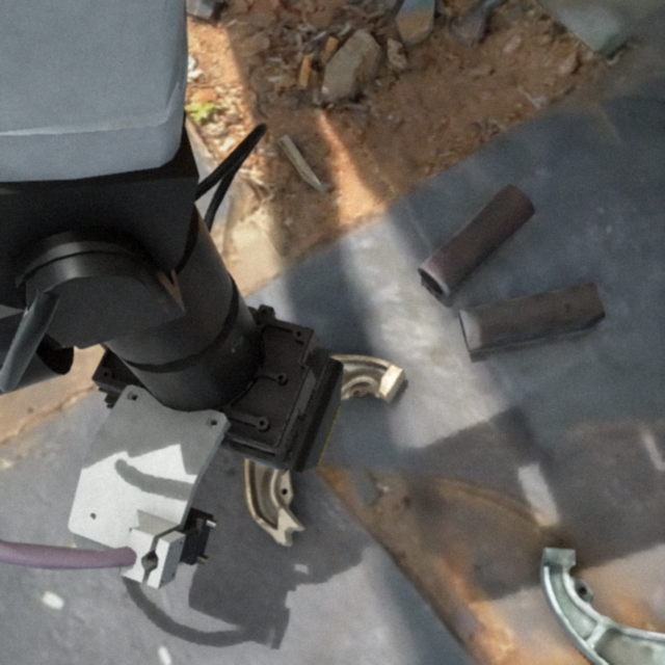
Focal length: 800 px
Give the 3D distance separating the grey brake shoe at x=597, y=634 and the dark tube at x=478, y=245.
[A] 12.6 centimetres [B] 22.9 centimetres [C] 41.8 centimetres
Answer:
B
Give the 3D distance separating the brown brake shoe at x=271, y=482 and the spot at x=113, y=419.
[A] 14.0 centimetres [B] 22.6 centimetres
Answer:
A
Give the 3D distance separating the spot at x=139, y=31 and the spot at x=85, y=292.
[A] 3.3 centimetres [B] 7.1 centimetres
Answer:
B
